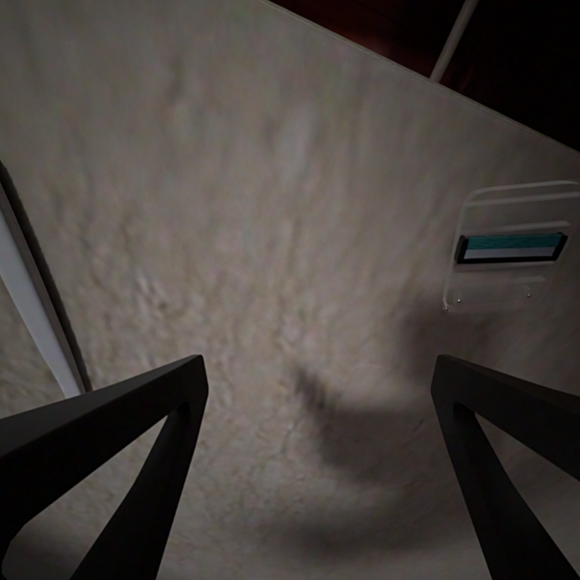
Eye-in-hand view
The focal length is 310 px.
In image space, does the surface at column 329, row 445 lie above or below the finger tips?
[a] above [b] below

[b]

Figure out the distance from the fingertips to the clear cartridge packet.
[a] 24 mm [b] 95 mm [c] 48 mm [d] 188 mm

[b]

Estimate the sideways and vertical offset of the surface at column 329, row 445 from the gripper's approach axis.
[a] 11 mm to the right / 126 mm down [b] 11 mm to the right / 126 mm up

[a]

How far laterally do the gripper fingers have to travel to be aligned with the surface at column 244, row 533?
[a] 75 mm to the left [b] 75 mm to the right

[a]

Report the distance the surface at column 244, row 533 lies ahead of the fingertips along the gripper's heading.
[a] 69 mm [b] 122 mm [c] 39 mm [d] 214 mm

[b]

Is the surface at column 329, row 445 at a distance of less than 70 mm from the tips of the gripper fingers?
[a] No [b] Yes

[a]

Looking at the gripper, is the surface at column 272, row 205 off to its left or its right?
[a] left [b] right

[a]

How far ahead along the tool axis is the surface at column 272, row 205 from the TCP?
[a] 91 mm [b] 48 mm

[b]

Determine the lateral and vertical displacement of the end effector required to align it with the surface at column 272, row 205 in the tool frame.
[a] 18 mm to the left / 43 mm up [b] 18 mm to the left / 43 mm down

[a]

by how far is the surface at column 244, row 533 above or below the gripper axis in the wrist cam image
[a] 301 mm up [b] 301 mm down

[b]

